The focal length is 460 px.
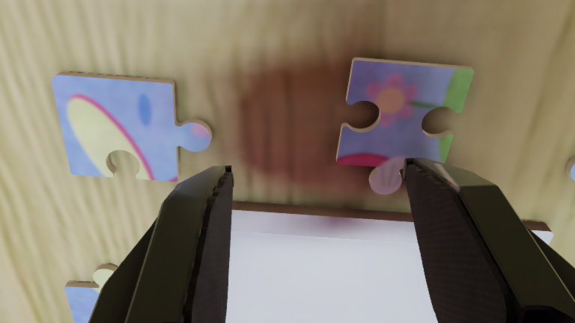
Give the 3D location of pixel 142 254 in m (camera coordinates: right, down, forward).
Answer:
(-0.024, 0.015, 0.075)

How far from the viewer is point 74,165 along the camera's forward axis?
12.7 cm

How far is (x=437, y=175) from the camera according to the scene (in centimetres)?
8.8

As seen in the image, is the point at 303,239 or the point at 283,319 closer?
the point at 303,239

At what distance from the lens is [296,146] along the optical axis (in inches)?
5.00

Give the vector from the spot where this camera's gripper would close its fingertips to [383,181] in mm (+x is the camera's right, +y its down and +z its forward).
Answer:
(19, 3, 21)

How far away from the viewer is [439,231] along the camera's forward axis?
0.084 m

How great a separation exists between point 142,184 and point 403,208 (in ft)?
0.259

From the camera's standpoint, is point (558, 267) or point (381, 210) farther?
point (381, 210)

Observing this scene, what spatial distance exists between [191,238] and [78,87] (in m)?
0.067

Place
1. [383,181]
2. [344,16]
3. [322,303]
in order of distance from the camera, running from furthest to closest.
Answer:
[322,303], [383,181], [344,16]

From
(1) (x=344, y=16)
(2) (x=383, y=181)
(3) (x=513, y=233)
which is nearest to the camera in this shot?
(3) (x=513, y=233)

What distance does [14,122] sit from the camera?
0.404ft

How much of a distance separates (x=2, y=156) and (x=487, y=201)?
0.126 meters

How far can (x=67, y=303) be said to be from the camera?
163 mm

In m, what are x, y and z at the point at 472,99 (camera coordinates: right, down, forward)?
(0.048, -0.016, 0.119)

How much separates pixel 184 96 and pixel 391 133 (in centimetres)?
5.6

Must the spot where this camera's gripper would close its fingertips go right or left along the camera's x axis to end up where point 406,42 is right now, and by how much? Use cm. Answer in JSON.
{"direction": "right", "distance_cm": 2.1}

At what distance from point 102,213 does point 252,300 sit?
58 mm

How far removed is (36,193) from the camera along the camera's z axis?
0.447 feet

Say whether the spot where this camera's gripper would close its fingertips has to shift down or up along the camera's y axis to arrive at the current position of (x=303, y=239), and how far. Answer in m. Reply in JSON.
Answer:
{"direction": "down", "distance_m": 0.022}

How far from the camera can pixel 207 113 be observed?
0.399ft

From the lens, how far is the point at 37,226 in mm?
143

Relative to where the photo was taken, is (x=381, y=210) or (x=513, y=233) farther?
(x=381, y=210)

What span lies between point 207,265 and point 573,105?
0.345 feet

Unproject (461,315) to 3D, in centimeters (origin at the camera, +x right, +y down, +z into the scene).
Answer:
(2.9, 2.5, 7.5)

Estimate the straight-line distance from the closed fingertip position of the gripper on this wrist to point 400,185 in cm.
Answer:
3.3
